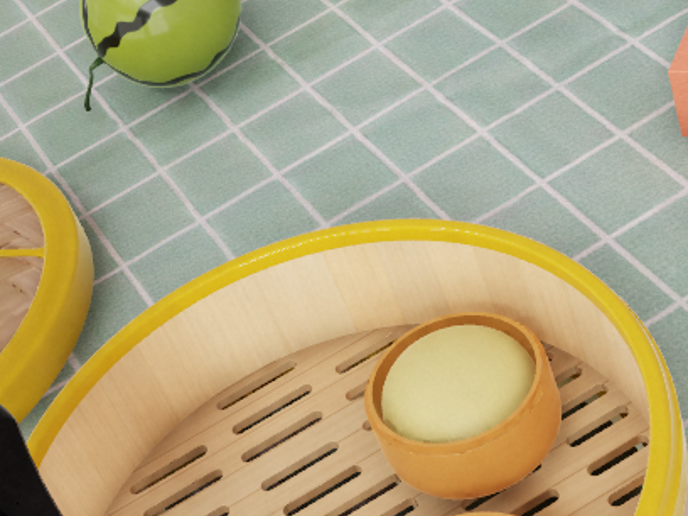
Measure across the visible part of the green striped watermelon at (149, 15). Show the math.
Physical size ≈ 7.4 cm
Endpoints: (81, 19), (241, 10)
Apparent size = √((241 − 81)² + (19 − 10)²) = 160 px
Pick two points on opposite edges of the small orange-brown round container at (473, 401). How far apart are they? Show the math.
Physical size ≈ 5.9 cm
Endpoints: (378, 440), (551, 371)
Apparent size = √((551 − 378)² + (440 − 371)²) = 186 px
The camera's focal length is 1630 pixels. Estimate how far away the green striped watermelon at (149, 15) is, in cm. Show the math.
Depth = focal length × physical size ÷ apparent size = 1630 × 7.4 ÷ 160 = 75.4 cm
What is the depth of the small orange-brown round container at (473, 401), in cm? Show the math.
Depth = focal length × physical size ÷ apparent size = 1630 × 5.9 ÷ 186 = 51.7 cm
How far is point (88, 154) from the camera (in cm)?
77.2
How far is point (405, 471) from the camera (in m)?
0.53
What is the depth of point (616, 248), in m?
0.61
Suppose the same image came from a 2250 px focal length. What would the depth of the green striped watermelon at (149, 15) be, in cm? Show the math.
Depth = focal length × physical size ÷ apparent size = 2250 × 7.4 ÷ 160 = 104.1 cm
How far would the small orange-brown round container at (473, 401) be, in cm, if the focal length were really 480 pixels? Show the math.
Depth = focal length × physical size ÷ apparent size = 480 × 5.9 ÷ 186 = 15.2 cm
